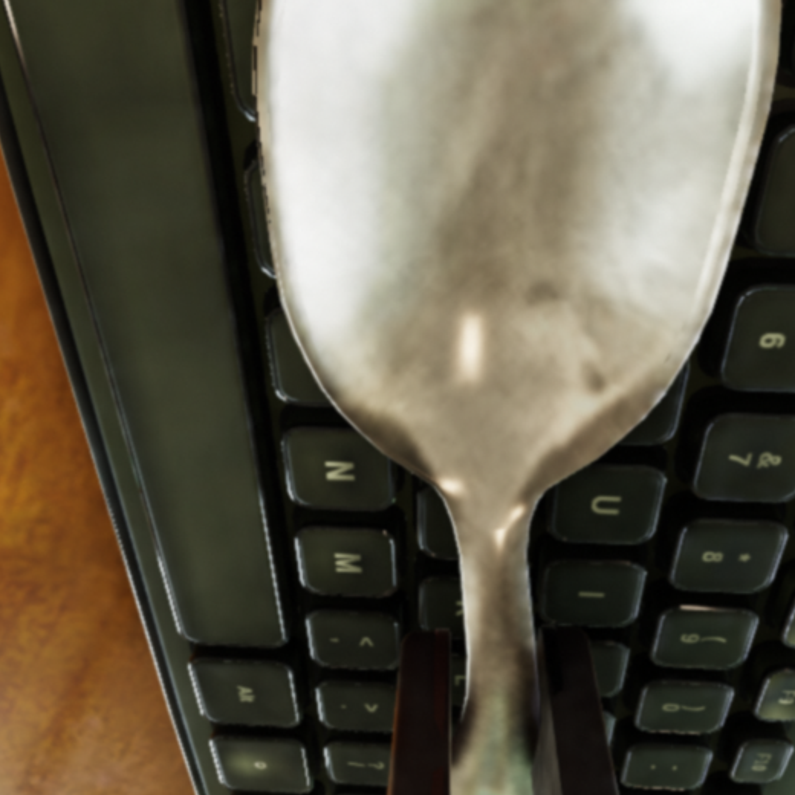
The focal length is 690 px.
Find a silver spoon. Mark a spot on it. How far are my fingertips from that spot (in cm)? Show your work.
Where the fingertips would meet: pixel (490, 677), depth ≈ 9.9 cm
Silver spoon: pixel (571, 42), depth ≈ 5.5 cm
Forward = object depth - fingertip depth = 5.5 - 9.9 = -4.4 cm
Right of the fingertips ≈ 0.3 cm
Down from the fingertips ≈ -7.3 cm
Straight-line distance = sqrt(forward^2 + right^2 + down^2) = sqrt((-4.4)^2 + 0.3^2 + (-7.3)^2) = 8.5 cm
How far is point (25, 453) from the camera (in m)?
0.124
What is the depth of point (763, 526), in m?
0.100
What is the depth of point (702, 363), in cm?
9.2
